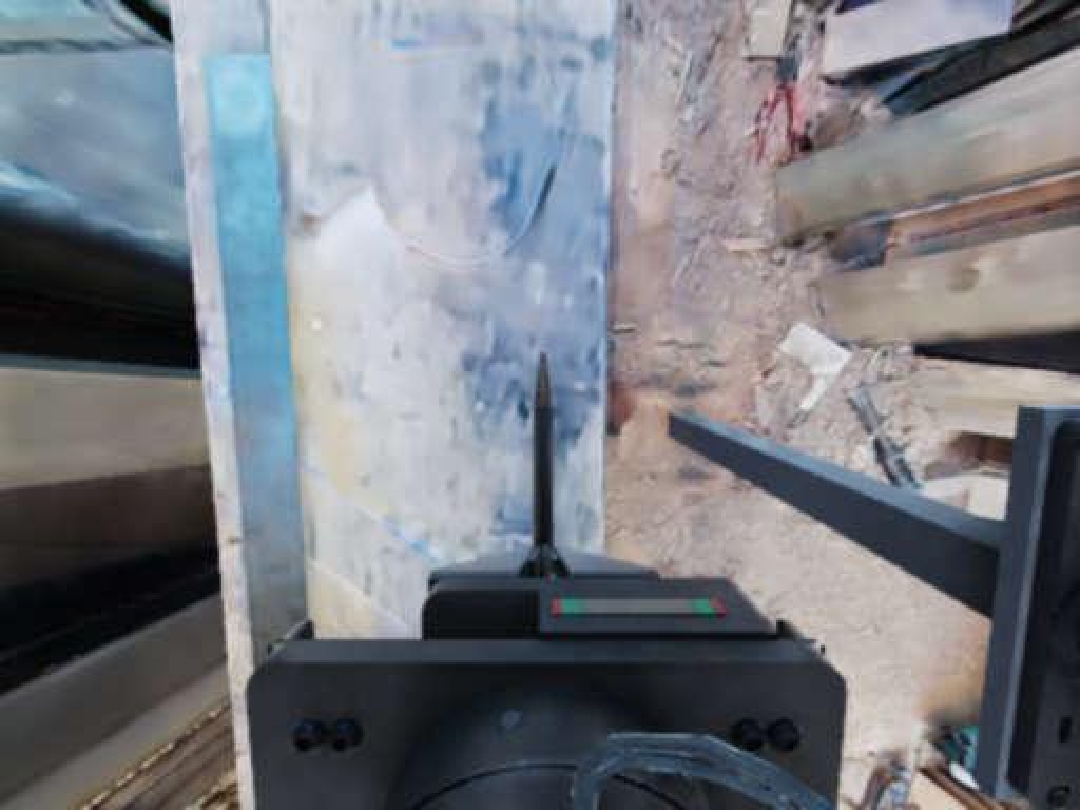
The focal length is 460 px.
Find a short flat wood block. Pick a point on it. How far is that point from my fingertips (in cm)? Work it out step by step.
Where the fingertips would meet: pixel (542, 567), depth ≈ 17.9 cm
Short flat wood block: pixel (768, 43), depth ≈ 73.9 cm
Ahead = object depth - fingertip depth = 73.9 - 17.9 = 56.0 cm
Right of the fingertips ≈ 37.0 cm
Down from the fingertips ≈ -65.0 cm
Distance = sqrt(ahead^2 + right^2 + down^2) = sqrt(56.0^2 + 37.0^2 + (-65.0)^2) = 93.4 cm
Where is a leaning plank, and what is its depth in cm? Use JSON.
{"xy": [1007, 129], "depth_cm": 56.6}
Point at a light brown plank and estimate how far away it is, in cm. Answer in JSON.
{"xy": [1003, 292], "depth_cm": 63.2}
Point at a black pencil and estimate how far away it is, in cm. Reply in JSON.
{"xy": [543, 515], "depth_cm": 17.0}
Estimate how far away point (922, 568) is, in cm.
30.4
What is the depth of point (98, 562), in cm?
45.5
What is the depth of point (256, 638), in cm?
21.4
